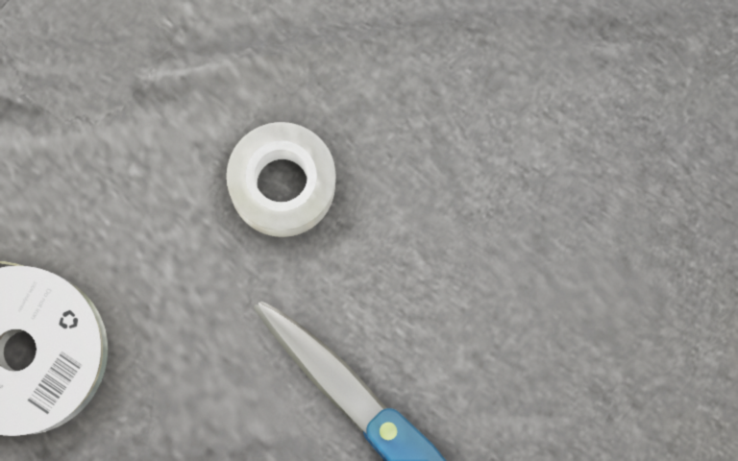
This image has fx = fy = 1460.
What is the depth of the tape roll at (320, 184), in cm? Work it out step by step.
True size ≈ 5.7 cm
Edge pixels: (281, 122), (281, 237)
Size in the image = 237 − 122 = 115 px
Distance = focal length × true size ÷ size in the image = 1460 × 5.7 ÷ 115 = 72.4 cm
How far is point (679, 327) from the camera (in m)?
0.734
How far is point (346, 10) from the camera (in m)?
0.749
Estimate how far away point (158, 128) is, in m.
0.735
